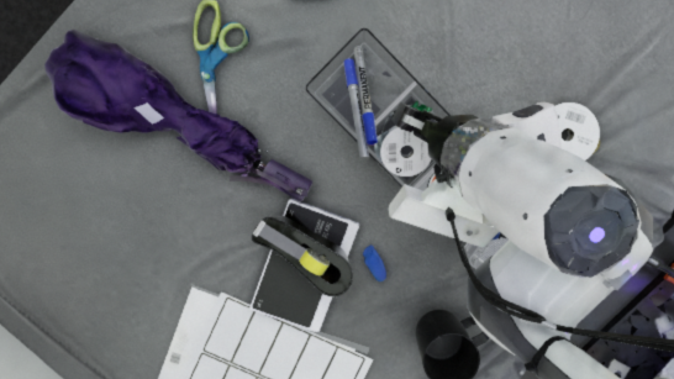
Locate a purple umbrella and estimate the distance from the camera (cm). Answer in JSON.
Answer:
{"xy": [93, 70], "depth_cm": 58.5}

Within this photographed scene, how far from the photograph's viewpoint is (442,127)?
448 mm

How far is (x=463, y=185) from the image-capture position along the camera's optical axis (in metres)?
0.376

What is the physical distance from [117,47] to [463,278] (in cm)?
64.6

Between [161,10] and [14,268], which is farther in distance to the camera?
[14,268]

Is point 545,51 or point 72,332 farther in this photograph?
point 72,332

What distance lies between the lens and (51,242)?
27.40 inches

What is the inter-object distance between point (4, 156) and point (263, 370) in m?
0.542

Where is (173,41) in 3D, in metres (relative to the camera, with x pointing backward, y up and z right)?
(-0.650, 0.231, -0.252)

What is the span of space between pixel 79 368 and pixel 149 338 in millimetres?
130

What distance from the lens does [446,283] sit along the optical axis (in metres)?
0.664

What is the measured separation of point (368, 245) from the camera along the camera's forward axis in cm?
66.3

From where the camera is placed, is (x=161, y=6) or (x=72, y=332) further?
(x=72, y=332)

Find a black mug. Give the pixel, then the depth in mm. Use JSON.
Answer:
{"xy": [456, 353], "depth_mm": 637}

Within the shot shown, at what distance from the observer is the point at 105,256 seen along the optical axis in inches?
27.28

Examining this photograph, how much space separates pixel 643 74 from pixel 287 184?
1.949 ft

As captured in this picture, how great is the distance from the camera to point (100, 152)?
2.215 ft

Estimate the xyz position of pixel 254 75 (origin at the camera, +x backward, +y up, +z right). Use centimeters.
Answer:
(-64.7, 17.9, -12.6)

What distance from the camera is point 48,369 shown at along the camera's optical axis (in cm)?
71.5

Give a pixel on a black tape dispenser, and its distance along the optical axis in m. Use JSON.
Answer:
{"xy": [295, 243], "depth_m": 0.598}
